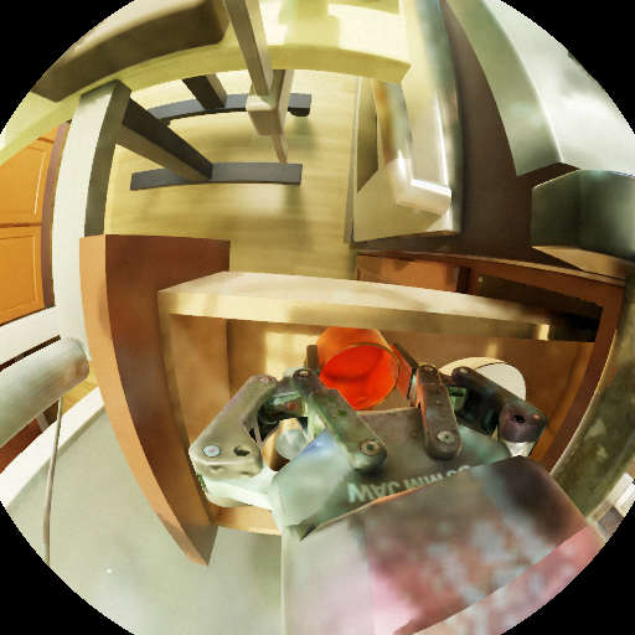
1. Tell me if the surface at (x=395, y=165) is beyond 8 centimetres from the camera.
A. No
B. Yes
B
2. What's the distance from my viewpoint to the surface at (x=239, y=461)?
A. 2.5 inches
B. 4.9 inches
A
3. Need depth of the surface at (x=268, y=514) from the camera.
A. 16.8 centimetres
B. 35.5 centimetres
A
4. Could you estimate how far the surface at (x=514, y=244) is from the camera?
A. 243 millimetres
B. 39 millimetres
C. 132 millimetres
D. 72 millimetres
C
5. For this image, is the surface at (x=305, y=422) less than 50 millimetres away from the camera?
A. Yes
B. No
B
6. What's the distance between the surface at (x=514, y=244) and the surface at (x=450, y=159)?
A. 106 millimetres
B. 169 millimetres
A
